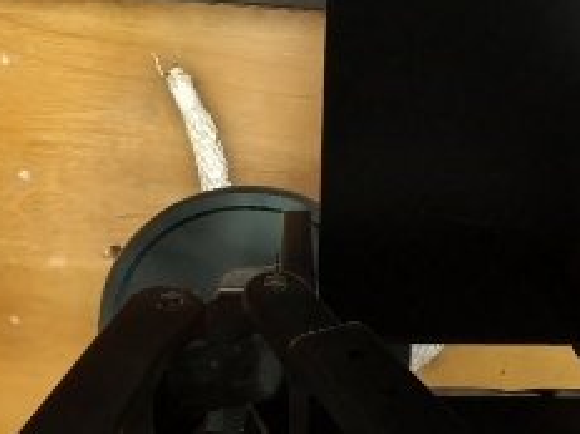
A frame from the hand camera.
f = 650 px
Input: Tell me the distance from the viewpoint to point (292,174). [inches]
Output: 16.0 in.
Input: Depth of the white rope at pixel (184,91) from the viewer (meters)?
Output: 0.381 m.
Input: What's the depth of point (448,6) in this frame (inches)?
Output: 4.1 in.
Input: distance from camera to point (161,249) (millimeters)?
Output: 233 mm.
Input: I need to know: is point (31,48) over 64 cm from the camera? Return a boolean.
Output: False
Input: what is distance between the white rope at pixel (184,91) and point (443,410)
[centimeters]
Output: 32.7 cm.
